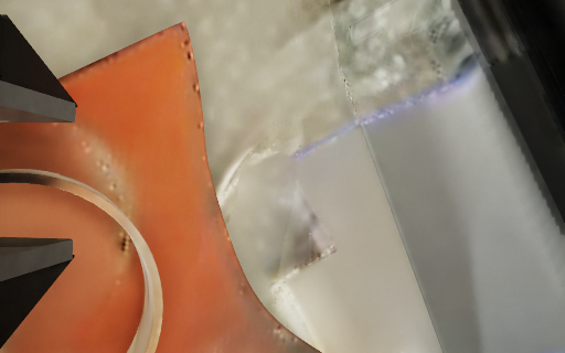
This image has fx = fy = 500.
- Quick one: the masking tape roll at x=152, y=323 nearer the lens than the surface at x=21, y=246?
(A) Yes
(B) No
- (B)
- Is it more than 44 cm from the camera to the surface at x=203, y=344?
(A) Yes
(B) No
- (B)
